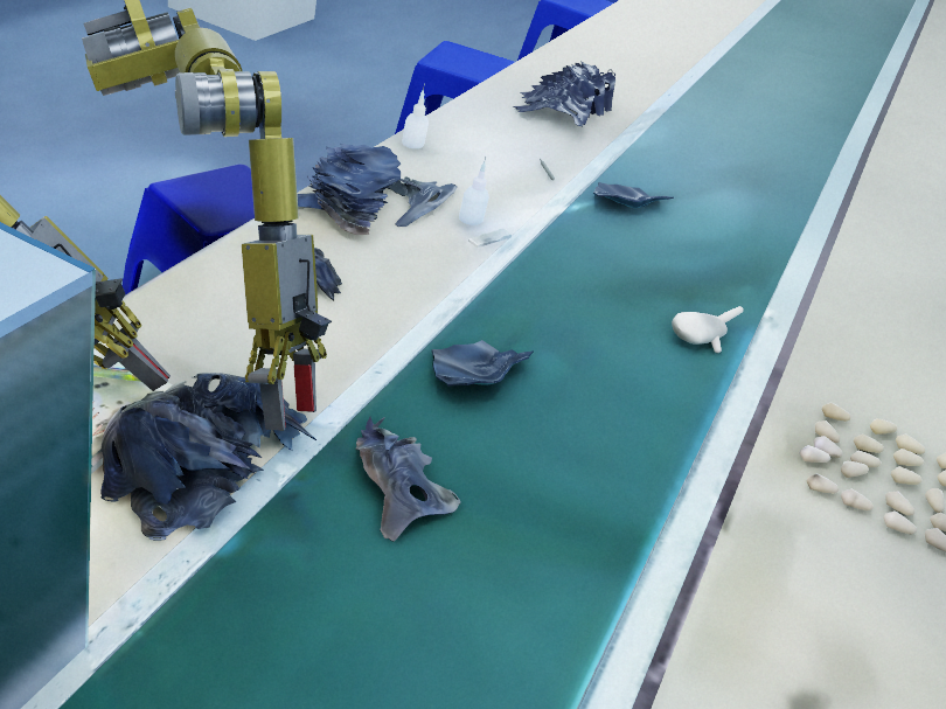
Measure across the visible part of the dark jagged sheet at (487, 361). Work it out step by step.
Real size: about 12.4 cm
Endpoints: (432, 365), (522, 360)
Size in pixels = sqrt((522 - 432)^2 + (365 - 360)^2) = 90 px
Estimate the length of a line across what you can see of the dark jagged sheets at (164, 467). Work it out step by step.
Real size: about 9.0 cm
Endpoints: (163, 503), (167, 418)
Size in pixels = sqrt((167 - 163)^2 + (503 - 418)^2) = 85 px
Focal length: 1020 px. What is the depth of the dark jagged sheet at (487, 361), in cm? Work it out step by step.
Distance = focal length * real size / size in pixels = 1020 * 12.4 / 90 = 140.5 cm
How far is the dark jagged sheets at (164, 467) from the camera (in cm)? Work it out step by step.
Distance = focal length * real size / size in pixels = 1020 * 9.0 / 85 = 108.0 cm
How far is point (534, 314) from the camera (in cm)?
152.0
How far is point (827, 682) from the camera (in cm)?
105.2
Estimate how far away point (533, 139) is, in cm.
203.3
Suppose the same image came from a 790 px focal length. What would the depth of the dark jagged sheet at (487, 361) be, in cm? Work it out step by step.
Distance = focal length * real size / size in pixels = 790 * 12.4 / 90 = 108.8 cm
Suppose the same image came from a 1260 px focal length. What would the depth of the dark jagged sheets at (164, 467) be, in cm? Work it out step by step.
Distance = focal length * real size / size in pixels = 1260 * 9.0 / 85 = 133.4 cm
